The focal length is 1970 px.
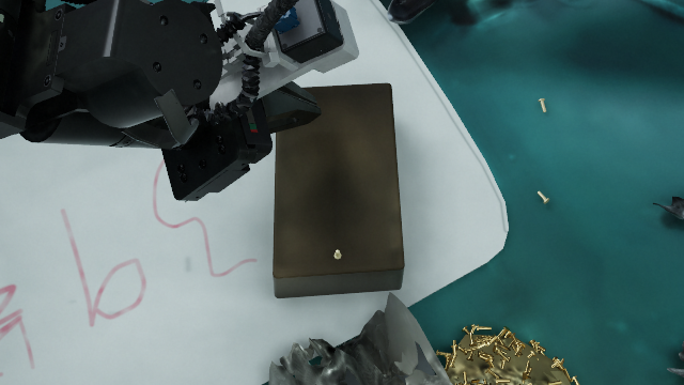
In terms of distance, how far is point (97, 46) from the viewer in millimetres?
1002

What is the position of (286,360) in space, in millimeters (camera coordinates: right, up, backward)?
(-34, -104, -1222)

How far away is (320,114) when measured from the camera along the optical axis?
3.971ft

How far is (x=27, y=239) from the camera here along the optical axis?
1257 millimetres

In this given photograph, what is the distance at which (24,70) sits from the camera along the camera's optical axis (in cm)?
105.2

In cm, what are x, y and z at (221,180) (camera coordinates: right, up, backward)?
(-6.9, 0.7, -113.7)

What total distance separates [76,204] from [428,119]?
23.4 centimetres

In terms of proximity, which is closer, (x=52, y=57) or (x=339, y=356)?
(x=52, y=57)

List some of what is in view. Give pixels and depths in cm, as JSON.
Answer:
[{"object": "dark brown block", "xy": [355, 172], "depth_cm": 122.6}]

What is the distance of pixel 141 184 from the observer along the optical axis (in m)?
1.271

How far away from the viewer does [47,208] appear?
126.4 cm

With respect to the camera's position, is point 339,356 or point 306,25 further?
point 339,356

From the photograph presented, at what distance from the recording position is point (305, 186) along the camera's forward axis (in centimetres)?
122.2

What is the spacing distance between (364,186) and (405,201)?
5.4 centimetres

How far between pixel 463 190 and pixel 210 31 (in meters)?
0.287

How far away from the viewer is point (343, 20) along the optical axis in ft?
3.638

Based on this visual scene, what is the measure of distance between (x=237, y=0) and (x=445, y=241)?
0.709 ft
